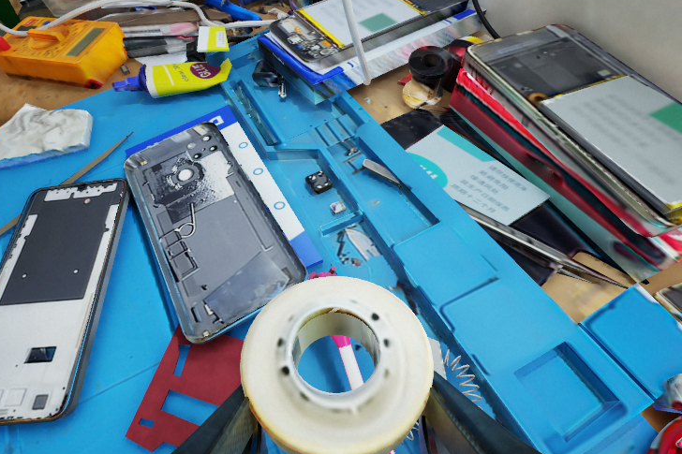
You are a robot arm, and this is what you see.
Q: Which is nearer to the fingertips of the gripper, the black spool at column 433, row 62 or the crumpled white tissue at column 29, row 136? Use a full sentence.
A: The jaws are nearer to one of the black spool at column 433, row 62 and the crumpled white tissue at column 29, row 136, namely the black spool.
Q: What translation, sideways and vertical only, points the jaws at the yellow multimeter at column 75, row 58? Round it. Use a full sentence.
A: Getting the TCP in line with the yellow multimeter takes 0.23m to the left and 0.12m up.
Q: The disassembled phone at column 44, row 251 left of the gripper? True or false?
A: true
Q: What is the lateral distance, with direction, from the gripper tips to the open phone at column 576, row 81? Round it. Use a full sentence.
A: The left/right displacement of the open phone at column 576, row 81 relative to the tool tip is 0.16m to the right.
Q: What up/down adjustment of the end effector, in its own frame, centers it on the open phone at column 576, row 81? Round it. Use a full sentence.
A: To line the gripper up with the open phone at column 576, row 81 in its own frame, it must move 0.10m up.
Q: From the fingertips, how far forward (along the gripper axis) is the yellow multimeter? Round it. Use a full sentence.
A: The forward offset of the yellow multimeter from the gripper's fingertips along the approach axis is 0.28m.
